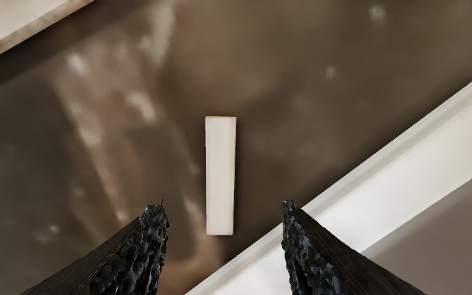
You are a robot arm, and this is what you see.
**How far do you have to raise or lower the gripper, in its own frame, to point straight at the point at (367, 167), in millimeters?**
Down by 13 millimeters.

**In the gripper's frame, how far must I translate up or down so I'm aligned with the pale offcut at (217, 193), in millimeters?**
Down by 32 millimeters.

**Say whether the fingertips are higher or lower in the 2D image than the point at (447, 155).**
Lower.

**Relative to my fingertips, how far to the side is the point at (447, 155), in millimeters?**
Right by 127 millimeters.

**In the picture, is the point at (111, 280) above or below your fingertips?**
Below.

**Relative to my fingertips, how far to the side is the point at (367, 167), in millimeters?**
Right by 87 millimeters.

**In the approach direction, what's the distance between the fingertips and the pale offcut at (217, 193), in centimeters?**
~5.4 centimeters.

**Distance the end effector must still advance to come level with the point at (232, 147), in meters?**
~0.059 meters.

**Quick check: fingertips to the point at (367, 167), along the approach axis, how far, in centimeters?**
~5.4 centimeters.

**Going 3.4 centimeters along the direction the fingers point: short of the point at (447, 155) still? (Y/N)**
Y.

